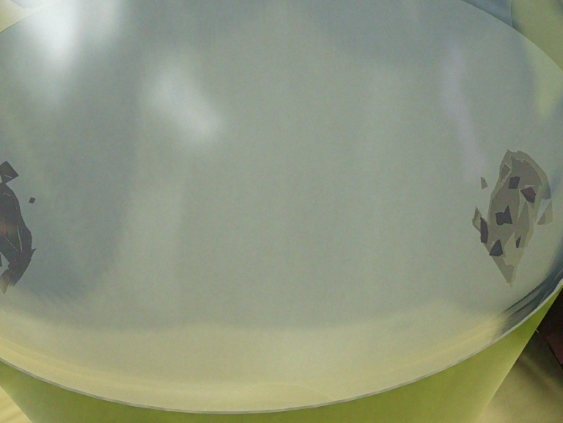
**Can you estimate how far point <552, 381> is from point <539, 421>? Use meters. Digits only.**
0.024

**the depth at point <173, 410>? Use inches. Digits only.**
1.2

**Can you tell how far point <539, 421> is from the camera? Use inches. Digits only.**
9.9

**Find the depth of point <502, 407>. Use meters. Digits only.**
0.255

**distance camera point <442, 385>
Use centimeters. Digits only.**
3.4

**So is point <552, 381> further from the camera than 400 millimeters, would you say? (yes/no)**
No.

